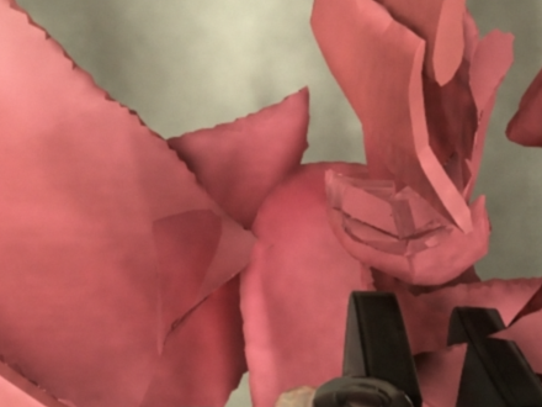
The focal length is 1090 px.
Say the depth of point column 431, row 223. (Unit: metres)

0.154m

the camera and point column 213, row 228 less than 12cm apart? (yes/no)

no

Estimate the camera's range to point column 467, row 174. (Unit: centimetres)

15.2cm

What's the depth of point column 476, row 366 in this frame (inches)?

6.0in

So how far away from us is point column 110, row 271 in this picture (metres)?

0.195m

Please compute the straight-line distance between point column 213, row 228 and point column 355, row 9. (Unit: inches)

3.3in

